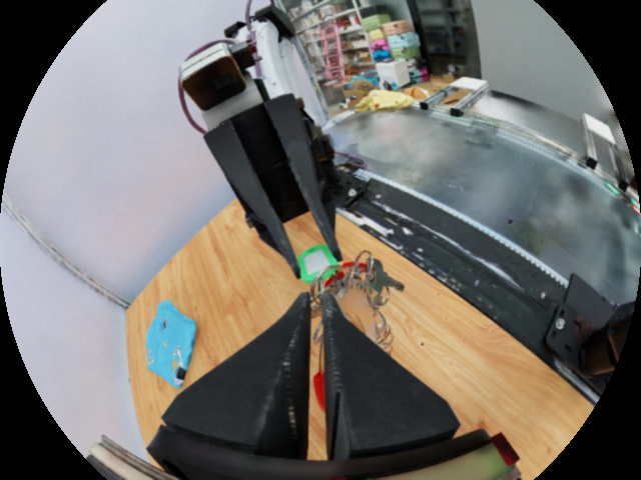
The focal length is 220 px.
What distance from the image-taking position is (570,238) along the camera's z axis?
0.681 ft

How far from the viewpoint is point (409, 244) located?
13.34 inches

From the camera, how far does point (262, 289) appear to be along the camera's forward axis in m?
0.39

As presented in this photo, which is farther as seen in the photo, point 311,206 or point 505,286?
point 505,286

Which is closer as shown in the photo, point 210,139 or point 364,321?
point 210,139

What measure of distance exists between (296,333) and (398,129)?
0.66 m

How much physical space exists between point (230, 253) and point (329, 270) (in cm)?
43.2

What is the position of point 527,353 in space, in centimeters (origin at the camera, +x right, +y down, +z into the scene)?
(27.0, 14.8, 17.0)

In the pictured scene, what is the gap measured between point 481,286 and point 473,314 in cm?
4.3

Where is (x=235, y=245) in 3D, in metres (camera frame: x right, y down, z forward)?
(-0.200, 0.013, 0.499)

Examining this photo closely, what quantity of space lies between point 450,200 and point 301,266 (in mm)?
350

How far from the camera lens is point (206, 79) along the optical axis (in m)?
0.11

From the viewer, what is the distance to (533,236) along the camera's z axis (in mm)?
249

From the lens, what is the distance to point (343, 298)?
0.397 feet

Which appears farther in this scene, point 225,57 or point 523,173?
point 523,173

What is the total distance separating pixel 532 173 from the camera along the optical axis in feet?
1.02

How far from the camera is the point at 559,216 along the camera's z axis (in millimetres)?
237
